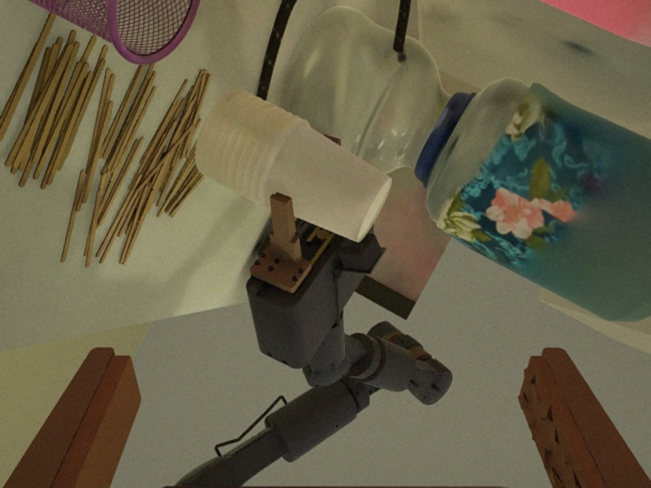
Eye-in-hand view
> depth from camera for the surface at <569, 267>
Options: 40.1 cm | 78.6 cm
78.6 cm
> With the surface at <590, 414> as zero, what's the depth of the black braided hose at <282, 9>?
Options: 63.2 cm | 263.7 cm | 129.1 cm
63.2 cm
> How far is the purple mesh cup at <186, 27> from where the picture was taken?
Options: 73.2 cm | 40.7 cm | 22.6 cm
40.7 cm
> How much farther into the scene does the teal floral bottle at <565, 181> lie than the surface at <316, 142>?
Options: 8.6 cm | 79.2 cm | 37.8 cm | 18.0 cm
37.8 cm
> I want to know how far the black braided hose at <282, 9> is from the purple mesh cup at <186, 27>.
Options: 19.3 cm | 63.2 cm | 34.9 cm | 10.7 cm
34.9 cm
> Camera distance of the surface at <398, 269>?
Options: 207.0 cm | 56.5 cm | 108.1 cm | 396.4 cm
108.1 cm
